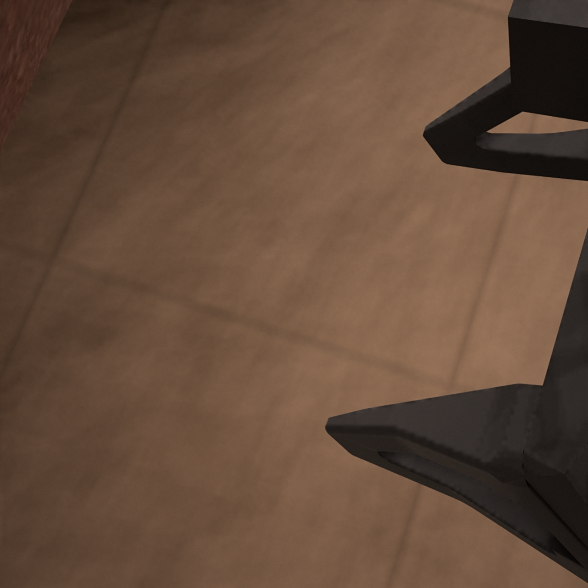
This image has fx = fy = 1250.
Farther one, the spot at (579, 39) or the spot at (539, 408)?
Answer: The spot at (539, 408) is farther.
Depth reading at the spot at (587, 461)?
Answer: Its depth is about 0.241 m.
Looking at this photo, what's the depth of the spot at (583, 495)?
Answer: About 0.242 m.
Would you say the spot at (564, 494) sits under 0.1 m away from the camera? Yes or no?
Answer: No
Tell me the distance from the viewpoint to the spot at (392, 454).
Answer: Roughly 0.309 m from the viewpoint.
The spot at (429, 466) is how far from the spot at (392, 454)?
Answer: About 0.010 m apart.
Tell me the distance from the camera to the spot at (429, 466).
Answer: Approximately 0.305 m.
